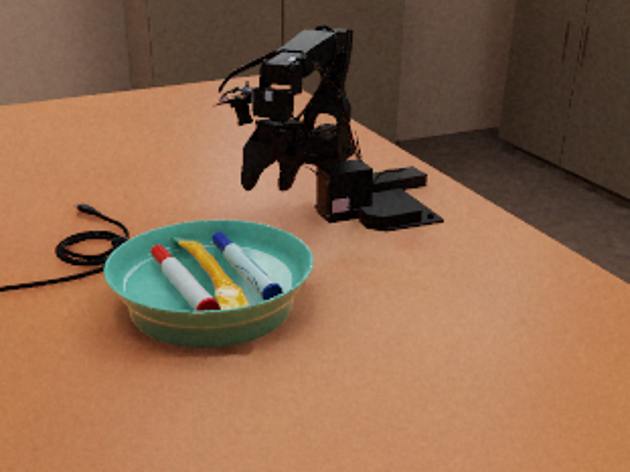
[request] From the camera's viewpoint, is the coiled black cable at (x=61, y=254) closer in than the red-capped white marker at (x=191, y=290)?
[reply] no
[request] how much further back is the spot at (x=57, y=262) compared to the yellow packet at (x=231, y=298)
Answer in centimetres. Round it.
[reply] 15
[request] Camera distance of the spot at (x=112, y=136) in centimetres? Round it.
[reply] 119
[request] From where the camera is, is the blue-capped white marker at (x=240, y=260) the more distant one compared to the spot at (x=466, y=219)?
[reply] no
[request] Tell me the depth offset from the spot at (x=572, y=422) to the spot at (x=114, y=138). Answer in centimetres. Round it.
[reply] 61
